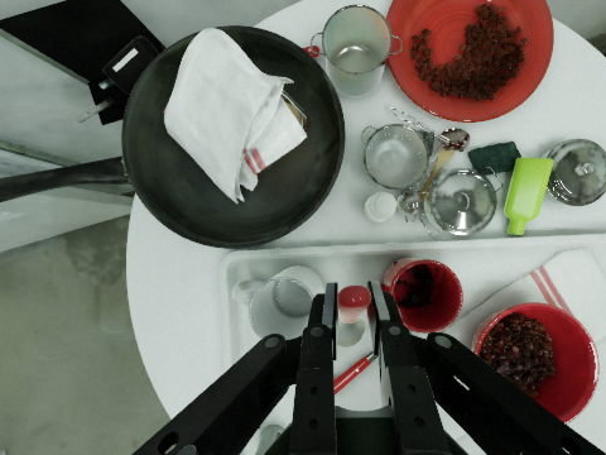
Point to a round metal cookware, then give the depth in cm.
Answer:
[581,169], 28.5 cm

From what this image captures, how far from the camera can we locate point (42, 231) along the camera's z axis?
1229mm

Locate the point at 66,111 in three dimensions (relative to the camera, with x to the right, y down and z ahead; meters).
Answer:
(-0.591, -0.298, 0.735)

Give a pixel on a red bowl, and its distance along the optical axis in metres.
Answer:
(571, 370), 0.276 metres

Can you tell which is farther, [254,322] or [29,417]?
[29,417]

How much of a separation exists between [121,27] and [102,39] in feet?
0.168

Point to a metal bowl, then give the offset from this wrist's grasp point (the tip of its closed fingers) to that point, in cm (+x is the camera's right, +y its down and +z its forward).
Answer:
(402,156), offset (12.9, -15.3, 21.4)

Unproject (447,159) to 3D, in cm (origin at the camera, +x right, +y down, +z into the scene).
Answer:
(23.3, -10.7, 34.8)

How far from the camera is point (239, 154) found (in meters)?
0.326

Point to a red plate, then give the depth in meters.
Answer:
(452, 17), 0.353 meters

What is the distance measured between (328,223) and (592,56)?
1.655 feet

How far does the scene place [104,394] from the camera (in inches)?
50.28

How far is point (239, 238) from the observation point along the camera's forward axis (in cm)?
37.9

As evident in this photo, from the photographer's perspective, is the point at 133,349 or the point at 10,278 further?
the point at 10,278

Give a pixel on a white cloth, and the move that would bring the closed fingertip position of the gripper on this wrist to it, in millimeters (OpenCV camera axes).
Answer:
(245,119), offset (-95, -169, 158)

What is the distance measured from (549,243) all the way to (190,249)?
0.552 m

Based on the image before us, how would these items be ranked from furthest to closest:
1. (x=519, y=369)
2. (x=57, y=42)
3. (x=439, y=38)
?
(x=57, y=42) → (x=439, y=38) → (x=519, y=369)

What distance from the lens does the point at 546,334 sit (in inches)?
11.71

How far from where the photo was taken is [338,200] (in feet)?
1.257

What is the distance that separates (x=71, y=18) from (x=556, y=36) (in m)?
0.815

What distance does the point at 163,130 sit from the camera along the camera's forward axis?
0.420m

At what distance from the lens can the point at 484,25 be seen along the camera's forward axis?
1.108 feet
